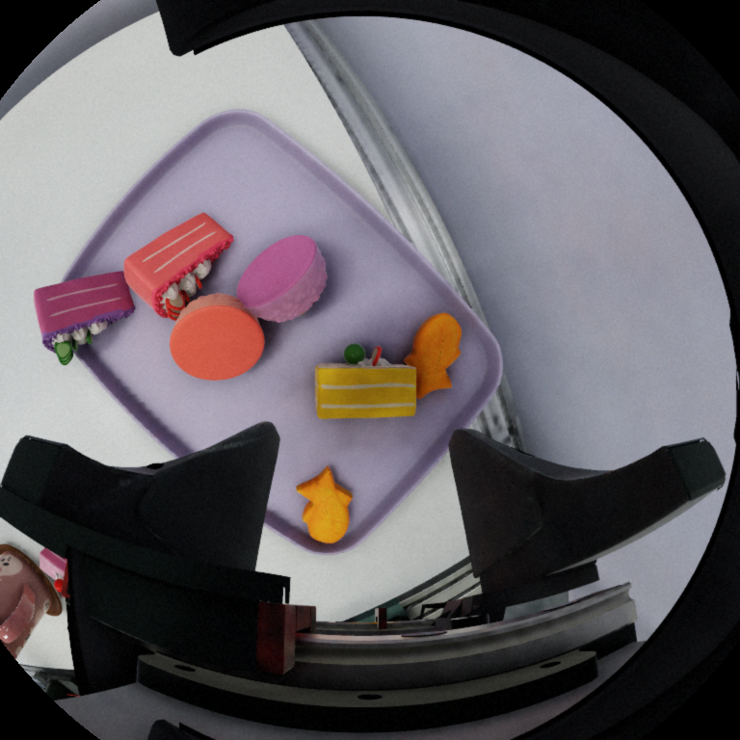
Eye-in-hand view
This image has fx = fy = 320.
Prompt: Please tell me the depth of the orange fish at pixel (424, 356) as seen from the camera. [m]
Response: 0.220 metres

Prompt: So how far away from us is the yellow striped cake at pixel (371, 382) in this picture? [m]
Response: 0.197 metres

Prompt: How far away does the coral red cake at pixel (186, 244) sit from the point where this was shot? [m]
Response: 0.164 metres

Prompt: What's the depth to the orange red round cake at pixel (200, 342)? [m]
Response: 0.161 metres

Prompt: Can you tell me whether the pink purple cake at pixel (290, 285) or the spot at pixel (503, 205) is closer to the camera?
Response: the pink purple cake at pixel (290, 285)

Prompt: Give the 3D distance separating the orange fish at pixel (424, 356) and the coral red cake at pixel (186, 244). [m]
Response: 0.178 metres

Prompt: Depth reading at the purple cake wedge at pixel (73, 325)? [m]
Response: 0.134 metres

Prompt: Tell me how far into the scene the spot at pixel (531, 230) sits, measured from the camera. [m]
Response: 0.194 metres

